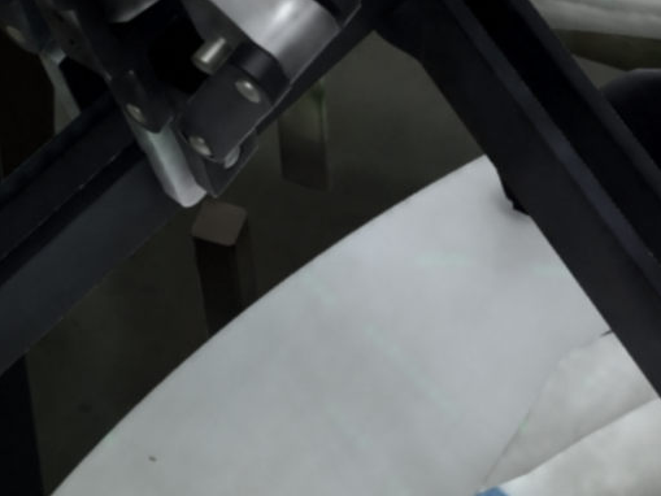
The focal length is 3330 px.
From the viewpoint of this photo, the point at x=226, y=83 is 0.57 m away.
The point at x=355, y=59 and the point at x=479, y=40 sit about 1.32 m from each other.
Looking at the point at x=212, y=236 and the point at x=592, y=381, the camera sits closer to the point at x=592, y=381.
